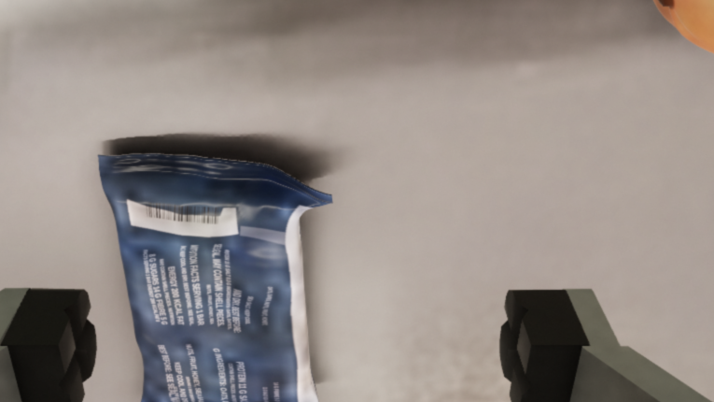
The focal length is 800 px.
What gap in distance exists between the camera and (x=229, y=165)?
220mm

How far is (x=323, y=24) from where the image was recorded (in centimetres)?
21.0

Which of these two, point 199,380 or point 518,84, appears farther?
point 199,380

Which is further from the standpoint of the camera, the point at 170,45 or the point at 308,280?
the point at 308,280

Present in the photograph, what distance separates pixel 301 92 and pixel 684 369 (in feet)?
0.549

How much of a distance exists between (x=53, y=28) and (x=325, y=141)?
0.080 meters

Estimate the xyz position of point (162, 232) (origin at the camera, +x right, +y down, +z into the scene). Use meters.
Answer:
(-0.056, 0.009, 0.228)

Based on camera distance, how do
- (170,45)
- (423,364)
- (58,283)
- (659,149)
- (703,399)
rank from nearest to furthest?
1. (703,399)
2. (170,45)
3. (659,149)
4. (58,283)
5. (423,364)

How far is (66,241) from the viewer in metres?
0.246

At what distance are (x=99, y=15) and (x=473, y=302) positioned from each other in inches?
5.73

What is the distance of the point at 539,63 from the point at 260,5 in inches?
3.01

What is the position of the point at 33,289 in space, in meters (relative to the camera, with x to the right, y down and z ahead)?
(-0.058, 0.016, 0.140)

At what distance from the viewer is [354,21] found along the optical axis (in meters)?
0.209

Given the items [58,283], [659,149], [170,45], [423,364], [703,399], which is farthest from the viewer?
[423,364]

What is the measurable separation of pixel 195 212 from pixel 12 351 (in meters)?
0.100

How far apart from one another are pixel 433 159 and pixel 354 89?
3.2cm

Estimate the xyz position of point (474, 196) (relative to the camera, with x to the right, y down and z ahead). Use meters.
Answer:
(0.035, -0.001, 0.241)

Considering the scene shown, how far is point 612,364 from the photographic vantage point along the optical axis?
127 mm

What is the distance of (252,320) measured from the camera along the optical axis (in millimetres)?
246

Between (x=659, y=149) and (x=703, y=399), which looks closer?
(x=703, y=399)

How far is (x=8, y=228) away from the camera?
0.243 meters

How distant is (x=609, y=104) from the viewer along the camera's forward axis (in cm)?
22.5

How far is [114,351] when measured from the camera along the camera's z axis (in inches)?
10.72
